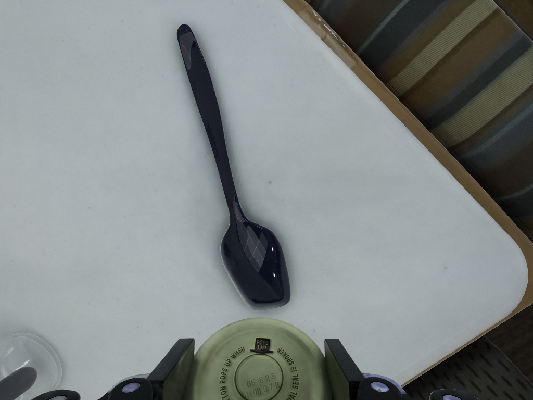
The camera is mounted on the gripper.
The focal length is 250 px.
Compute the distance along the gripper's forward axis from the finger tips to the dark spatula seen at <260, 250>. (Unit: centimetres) ~6.5 centimetres.
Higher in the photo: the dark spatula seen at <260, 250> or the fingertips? The dark spatula seen at <260, 250>.
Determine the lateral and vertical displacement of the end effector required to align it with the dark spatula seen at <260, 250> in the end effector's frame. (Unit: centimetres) 0.1 centimetres left, 4.6 centimetres up.
